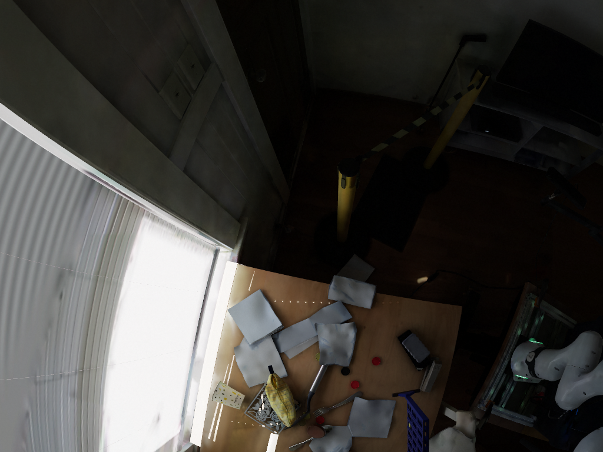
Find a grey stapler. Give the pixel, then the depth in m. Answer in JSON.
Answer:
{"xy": [430, 369], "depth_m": 0.850}

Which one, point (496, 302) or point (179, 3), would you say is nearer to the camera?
point (179, 3)

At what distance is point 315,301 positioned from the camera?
1.01 metres

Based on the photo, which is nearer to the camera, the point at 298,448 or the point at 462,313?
the point at 298,448

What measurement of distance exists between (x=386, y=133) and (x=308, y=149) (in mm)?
597

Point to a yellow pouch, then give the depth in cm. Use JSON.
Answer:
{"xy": [277, 393], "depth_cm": 87.0}

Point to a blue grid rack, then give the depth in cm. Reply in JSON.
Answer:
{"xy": [416, 438], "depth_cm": 61.3}

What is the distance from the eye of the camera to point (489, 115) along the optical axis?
1531 millimetres

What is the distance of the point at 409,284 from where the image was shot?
5.502 ft

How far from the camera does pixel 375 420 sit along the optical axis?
0.85 meters

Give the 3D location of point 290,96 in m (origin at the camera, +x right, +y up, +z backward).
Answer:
(-0.065, 0.777, -1.577)

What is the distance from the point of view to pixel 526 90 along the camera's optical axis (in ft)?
3.90

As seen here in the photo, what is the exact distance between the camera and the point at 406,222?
1.78 meters

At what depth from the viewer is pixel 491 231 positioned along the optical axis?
1686 millimetres

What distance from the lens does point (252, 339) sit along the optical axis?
0.97 m

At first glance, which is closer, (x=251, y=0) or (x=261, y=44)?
(x=251, y=0)

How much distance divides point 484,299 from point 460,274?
264 millimetres

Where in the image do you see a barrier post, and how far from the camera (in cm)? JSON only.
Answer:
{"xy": [333, 249], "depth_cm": 173.8}

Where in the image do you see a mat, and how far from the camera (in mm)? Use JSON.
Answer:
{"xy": [381, 205], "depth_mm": 1831}

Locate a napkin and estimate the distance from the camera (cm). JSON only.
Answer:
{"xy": [372, 425], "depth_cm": 84.8}

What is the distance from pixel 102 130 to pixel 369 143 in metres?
1.83

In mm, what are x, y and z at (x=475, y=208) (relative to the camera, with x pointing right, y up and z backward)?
(1228, 127, -1744)

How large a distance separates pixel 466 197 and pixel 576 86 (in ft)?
3.67
